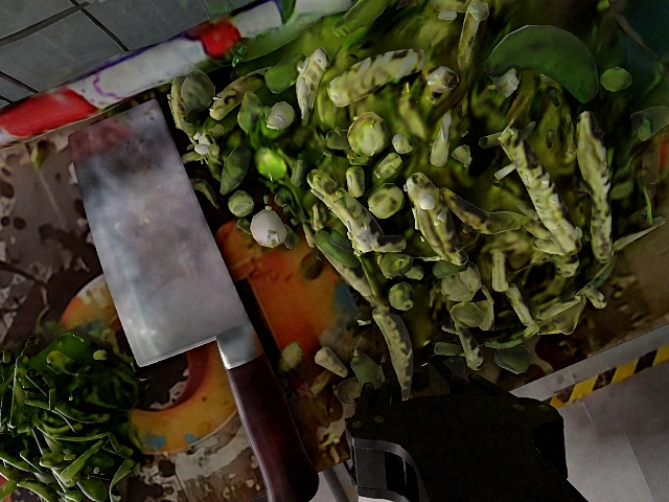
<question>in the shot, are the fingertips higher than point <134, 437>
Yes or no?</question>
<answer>Yes.</answer>
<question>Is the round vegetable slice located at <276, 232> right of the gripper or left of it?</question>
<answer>Left.</answer>
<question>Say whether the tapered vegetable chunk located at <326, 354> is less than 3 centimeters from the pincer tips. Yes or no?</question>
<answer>No.</answer>
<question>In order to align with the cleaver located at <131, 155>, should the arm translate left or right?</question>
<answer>Left.</answer>
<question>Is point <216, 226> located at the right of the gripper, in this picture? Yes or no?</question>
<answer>No.</answer>
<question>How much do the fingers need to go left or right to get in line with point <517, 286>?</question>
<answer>0.07 meters to the right.</answer>
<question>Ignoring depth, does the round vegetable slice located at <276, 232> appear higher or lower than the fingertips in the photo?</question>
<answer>Higher.</answer>
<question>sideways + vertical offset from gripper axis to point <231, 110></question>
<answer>0.12 meters to the left and 0.18 meters up.</answer>
